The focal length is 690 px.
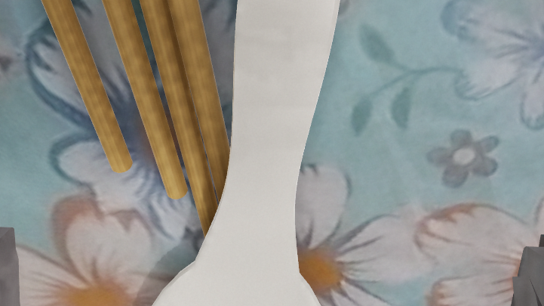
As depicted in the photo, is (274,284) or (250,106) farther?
(274,284)

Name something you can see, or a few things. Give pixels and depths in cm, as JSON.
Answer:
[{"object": "chopstick", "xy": [206, 93], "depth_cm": 16.2}]

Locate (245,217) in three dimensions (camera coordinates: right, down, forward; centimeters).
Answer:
(-0.6, 1.6, 16.7)

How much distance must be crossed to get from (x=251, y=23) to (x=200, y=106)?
1.31 inches

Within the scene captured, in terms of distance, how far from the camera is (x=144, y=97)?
0.534 ft

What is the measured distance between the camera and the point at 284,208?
6.46 inches

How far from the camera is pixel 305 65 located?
14.0 cm

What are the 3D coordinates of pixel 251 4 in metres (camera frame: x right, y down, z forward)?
(-0.004, -0.029, 0.136)

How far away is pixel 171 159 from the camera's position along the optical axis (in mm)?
173

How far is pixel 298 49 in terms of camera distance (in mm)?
139

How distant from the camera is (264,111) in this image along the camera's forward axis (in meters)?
0.145

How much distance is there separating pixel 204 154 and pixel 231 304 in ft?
0.157

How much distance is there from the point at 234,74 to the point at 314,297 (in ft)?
0.247

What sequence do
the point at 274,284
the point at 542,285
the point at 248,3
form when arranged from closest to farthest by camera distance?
the point at 542,285 → the point at 248,3 → the point at 274,284

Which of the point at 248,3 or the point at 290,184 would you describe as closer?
the point at 248,3

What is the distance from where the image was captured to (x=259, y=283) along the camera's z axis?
188 mm

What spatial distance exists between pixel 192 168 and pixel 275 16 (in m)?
0.053

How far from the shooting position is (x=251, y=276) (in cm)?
18.6
